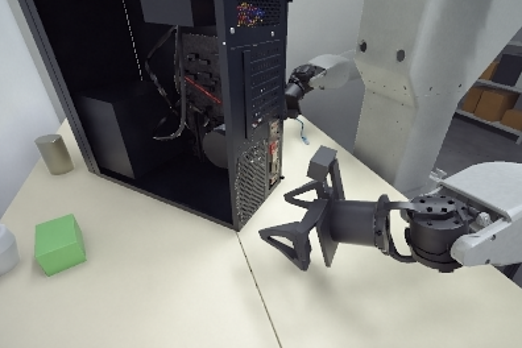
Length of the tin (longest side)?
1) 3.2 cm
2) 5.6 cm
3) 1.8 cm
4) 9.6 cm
4)

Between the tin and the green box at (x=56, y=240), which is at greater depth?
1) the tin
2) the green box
1)

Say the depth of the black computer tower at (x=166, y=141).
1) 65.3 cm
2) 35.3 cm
1)

